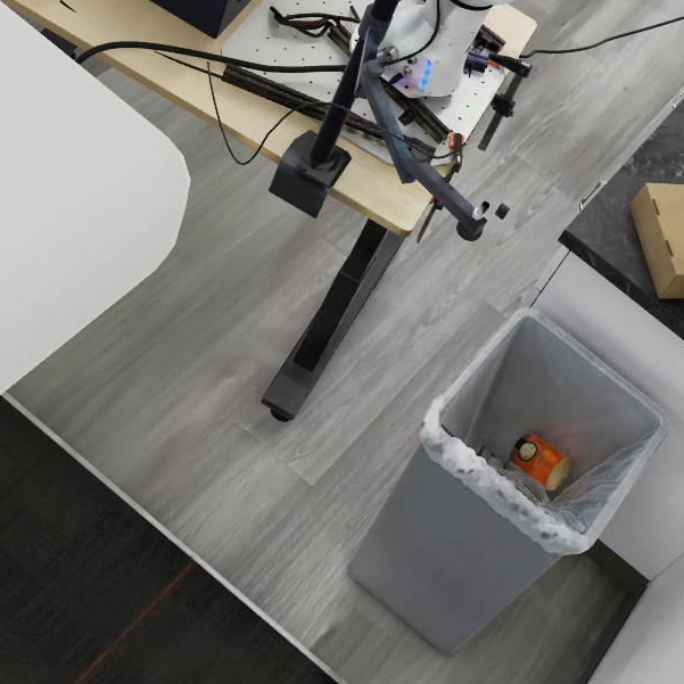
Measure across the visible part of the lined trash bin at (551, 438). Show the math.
Physical size: about 37.4 cm
Opposite edges: (463, 368), (624, 496)
Size in pixels = sqrt((624 - 463)^2 + (496 - 368)^2) = 206 px
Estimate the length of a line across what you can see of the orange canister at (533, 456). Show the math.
Physical size: about 12.7 cm
Opposite edges: (515, 444), (564, 478)
Size in pixels = sqrt((564 - 515)^2 + (478 - 444)^2) = 60 px
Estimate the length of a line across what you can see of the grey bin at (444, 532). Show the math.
Physical size: about 31.1 cm
Opposite edges: (381, 507), (505, 606)
Size in pixels = sqrt((505 - 381)^2 + (606 - 507)^2) = 159 px
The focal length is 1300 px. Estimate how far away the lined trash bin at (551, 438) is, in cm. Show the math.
Depth = focal length * physical size / size in pixels = 1300 * 37.4 / 206 = 236.0 cm
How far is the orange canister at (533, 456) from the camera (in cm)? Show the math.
Depth = focal length * physical size / size in pixels = 1300 * 12.7 / 60 = 275.2 cm
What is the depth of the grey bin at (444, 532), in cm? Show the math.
Depth = focal length * physical size / size in pixels = 1300 * 31.1 / 159 = 254.3 cm
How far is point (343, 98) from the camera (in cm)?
215.9
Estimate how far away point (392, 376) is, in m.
3.158
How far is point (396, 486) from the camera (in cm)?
250.4
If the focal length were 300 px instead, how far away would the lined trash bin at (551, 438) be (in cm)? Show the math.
Depth = focal length * physical size / size in pixels = 300 * 37.4 / 206 = 54.5 cm
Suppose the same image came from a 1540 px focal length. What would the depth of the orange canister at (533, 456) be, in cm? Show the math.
Depth = focal length * physical size / size in pixels = 1540 * 12.7 / 60 = 326.0 cm
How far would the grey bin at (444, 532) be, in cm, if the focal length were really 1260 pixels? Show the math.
Depth = focal length * physical size / size in pixels = 1260 * 31.1 / 159 = 246.5 cm
